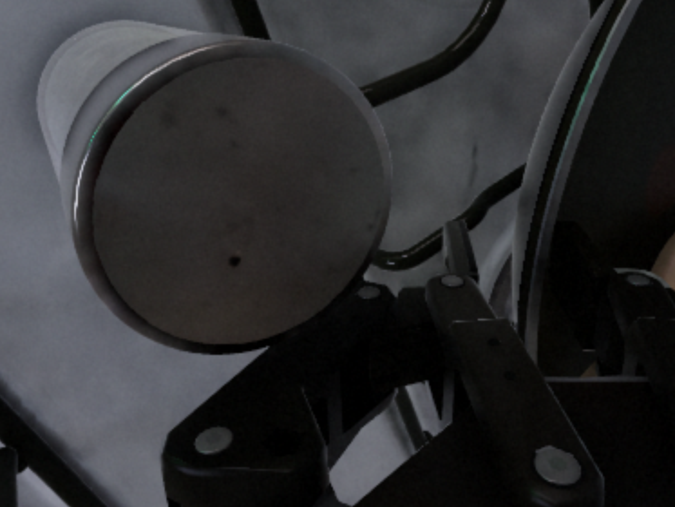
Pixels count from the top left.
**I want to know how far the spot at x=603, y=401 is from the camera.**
Approx. 9.1 cm

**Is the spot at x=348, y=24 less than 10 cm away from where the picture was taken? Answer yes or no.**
No

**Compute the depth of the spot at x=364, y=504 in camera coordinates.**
Approx. 7.7 cm

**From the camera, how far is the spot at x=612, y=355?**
Approx. 12.6 cm

